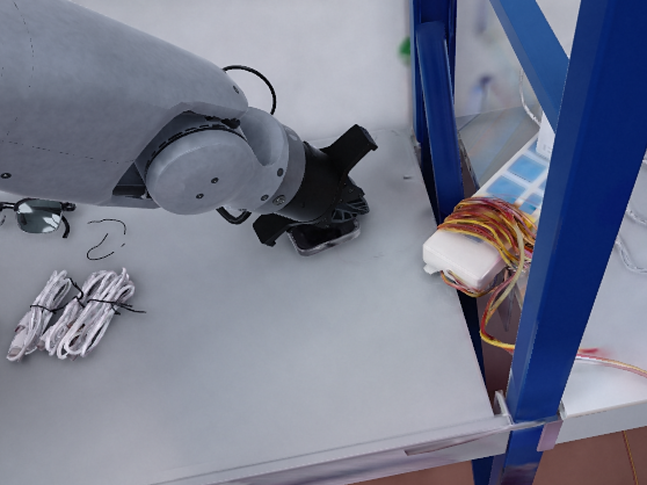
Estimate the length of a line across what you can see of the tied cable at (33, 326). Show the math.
Physical size ~ 9.3 cm
Opposite edges: (10, 360), (67, 278)
Apparent size = sqrt((67 - 10)**2 + (360 - 278)**2) = 100 px
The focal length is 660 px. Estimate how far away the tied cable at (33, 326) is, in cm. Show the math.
Distance = focal length * physical size / apparent size = 660 * 9.3 / 100 = 61.4 cm
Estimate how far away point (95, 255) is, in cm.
68.6
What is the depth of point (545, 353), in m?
0.458
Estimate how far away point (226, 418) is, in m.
0.565
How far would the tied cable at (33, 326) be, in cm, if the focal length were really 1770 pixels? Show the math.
Distance = focal length * physical size / apparent size = 1770 * 9.3 / 100 = 164.6 cm
